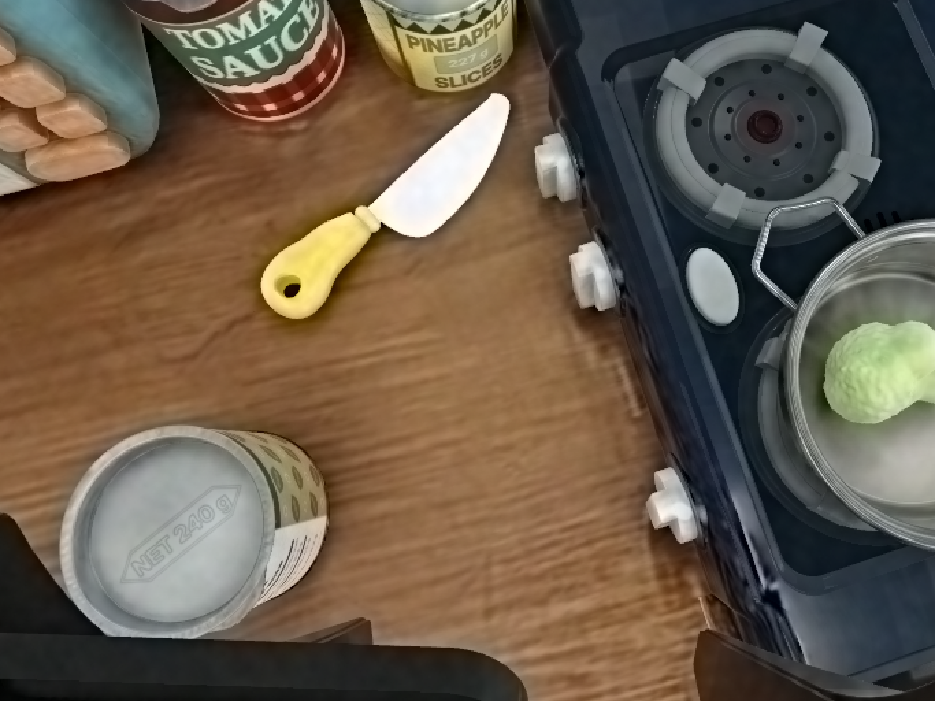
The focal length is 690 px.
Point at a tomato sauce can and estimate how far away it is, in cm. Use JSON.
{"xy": [269, 63], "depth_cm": 26.3}
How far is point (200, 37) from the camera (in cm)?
24.0
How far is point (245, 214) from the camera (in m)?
0.293
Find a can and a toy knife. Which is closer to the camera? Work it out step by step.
Can: pixel (289, 464), depth ≈ 24.7 cm
Toy knife: pixel (407, 204), depth ≈ 28.8 cm
Comparison: 24.7 < 28.8
Closer: can
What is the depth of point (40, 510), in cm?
26.9
